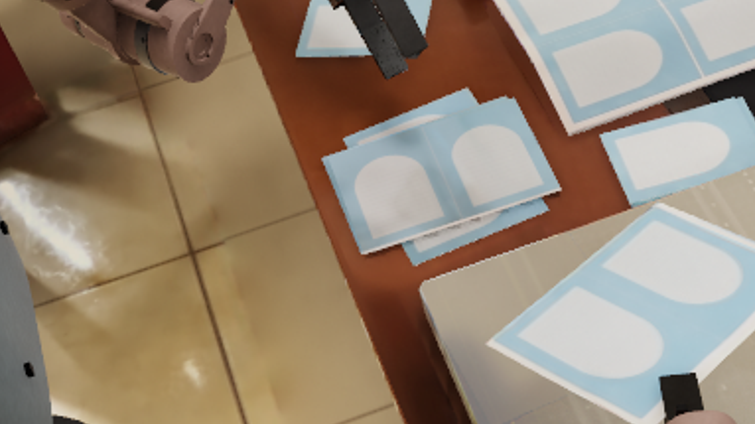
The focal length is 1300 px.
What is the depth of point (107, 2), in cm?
108.9
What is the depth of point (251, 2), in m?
1.450
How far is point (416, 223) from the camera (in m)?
1.223
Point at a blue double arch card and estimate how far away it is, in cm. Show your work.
Pixel: (493, 160)
Opposite edges: (441, 173), (535, 142)
Size in pixels = √((535 - 441)² + (173 - 142)²) = 99 px
Physical size ≈ 9.7 cm
Distance = focal length × physical size / size in pixels = 1300 × 9.7 / 99 = 127.4 cm
